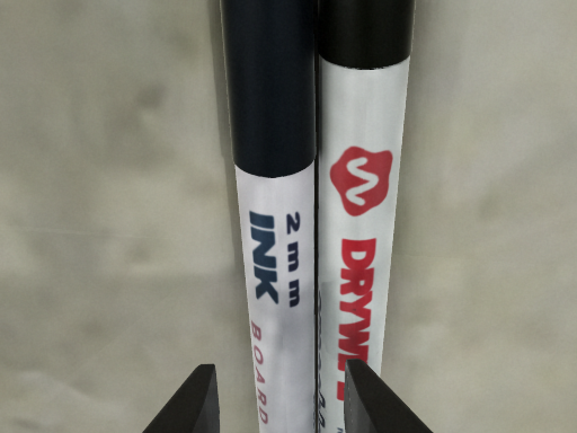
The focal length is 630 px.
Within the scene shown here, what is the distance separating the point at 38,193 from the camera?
123 millimetres

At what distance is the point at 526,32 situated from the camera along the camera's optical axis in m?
0.11

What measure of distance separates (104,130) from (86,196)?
1.6cm

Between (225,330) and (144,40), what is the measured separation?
0.07 metres

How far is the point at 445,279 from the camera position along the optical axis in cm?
14.1

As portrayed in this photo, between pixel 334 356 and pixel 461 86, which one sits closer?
pixel 461 86

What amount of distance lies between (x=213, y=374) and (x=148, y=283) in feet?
0.12

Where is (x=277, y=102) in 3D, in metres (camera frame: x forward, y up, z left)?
(0.097, 0.018, 0.002)

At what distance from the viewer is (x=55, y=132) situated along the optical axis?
11.5cm

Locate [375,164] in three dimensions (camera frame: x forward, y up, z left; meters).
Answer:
(0.104, 0.009, -0.015)

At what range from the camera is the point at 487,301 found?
146mm

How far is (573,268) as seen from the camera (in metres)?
0.14

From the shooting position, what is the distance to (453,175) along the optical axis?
4.89 inches

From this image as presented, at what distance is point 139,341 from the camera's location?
149 mm

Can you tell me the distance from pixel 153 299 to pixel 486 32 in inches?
3.48

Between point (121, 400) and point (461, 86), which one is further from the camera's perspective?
point (121, 400)

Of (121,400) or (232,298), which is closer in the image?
(232,298)
